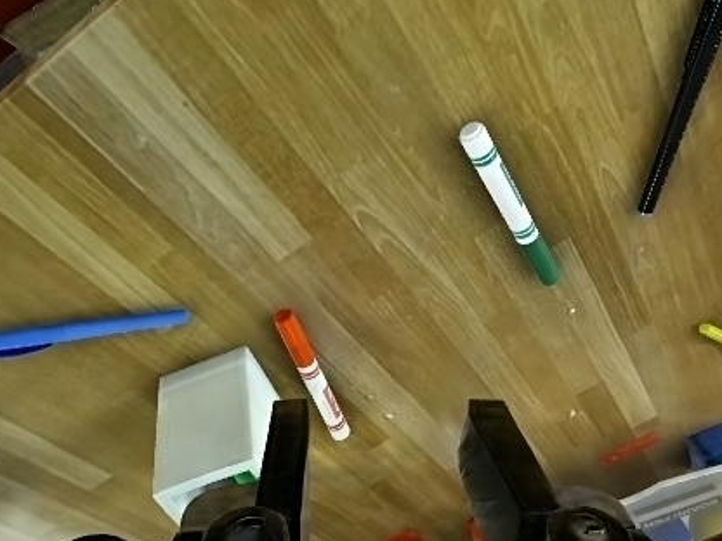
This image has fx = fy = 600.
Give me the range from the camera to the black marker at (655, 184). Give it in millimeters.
about 391 mm
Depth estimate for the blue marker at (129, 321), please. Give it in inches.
about 14.6 in
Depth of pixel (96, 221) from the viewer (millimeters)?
about 336 mm
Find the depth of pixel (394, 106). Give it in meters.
about 0.334 m
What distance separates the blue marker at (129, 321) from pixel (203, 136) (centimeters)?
about 13.1 cm
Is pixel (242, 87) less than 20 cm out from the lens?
nope
